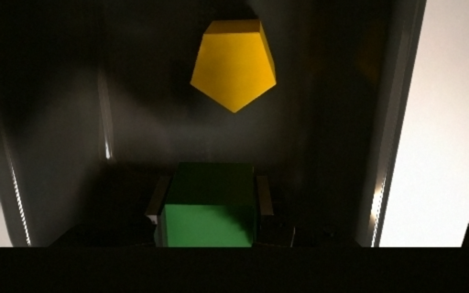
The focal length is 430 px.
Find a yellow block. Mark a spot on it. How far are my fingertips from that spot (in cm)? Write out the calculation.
Where the fingertips would meet: at (213, 199), depth ≈ 20.2 cm
Yellow block: at (234, 57), depth ≈ 19.4 cm
Ahead = object depth - fingertip depth = 19.4 - 20.2 = -0.8 cm
Right of the fingertips ≈ 1.0 cm
Down from the fingertips ≈ -6.5 cm
Total distance = √(ahead² + right² + down²) = √((-0.8)² + 1.0² + (-6.5)²) = 6.6 cm
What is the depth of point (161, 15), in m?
0.23
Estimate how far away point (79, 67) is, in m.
0.23
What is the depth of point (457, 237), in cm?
20.2
